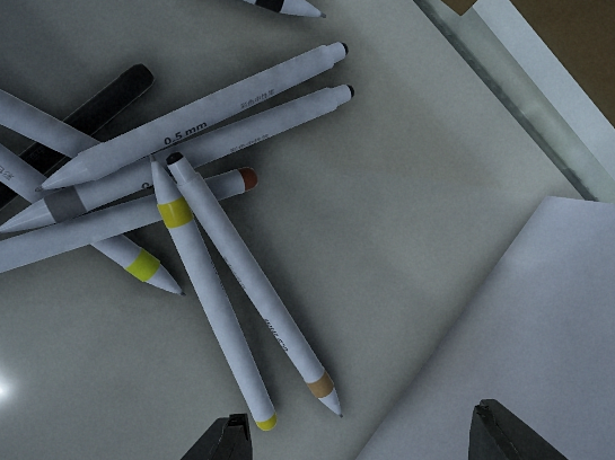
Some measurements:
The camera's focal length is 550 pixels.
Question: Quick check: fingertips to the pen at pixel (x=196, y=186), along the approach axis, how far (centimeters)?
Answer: ~11.3cm

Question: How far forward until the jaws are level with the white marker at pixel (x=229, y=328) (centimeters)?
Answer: ~10.7cm

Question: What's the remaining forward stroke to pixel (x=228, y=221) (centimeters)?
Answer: ~11.6cm

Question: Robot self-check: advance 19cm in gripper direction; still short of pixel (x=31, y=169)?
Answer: nope

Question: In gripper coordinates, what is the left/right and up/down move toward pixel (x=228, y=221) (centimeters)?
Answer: left: 4.3cm, then down: 1.3cm

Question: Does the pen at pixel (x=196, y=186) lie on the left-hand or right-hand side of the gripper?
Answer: left

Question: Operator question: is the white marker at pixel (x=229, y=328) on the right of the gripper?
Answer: nope

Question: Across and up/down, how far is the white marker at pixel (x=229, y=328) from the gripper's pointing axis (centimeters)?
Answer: left: 4.5cm, then down: 5.5cm

